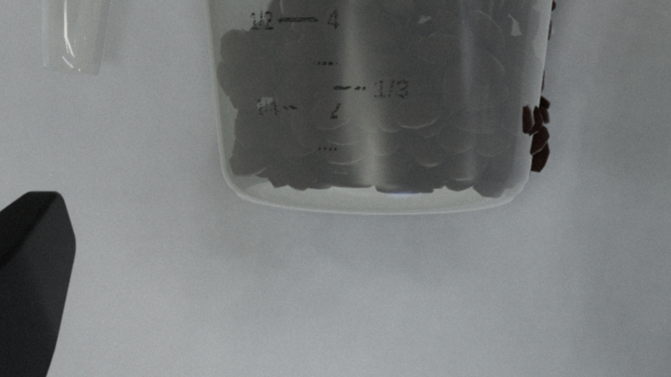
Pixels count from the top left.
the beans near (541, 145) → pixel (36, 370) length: 104 millimeters.
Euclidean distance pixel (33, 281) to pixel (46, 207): 10 millimeters.
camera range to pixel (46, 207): 97 millimeters.
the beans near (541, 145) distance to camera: 156 millimeters.
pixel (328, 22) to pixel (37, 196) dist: 58 millimeters.
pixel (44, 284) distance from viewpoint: 96 millimeters.
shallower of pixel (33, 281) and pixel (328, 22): Pixel (33, 281).
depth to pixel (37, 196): 99 millimeters.
